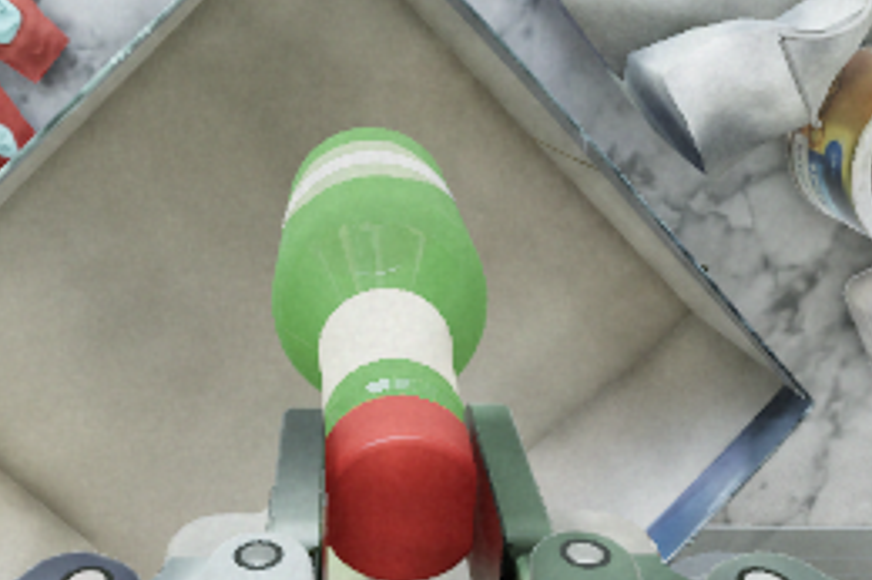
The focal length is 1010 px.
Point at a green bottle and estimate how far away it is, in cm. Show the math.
Pixel: (360, 249)
Endpoints: (272, 288), (482, 267)
Span in pixels = sqrt((482 - 272)^2 + (288 - 267)^2) = 211 px
Actual span: about 4.6 cm
Distance from the camera = focal length * actual span / span in pixels = 1010 * 4.6 / 211 = 22.0 cm
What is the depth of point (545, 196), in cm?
46.9
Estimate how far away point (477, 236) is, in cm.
47.2
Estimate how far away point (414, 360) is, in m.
0.168
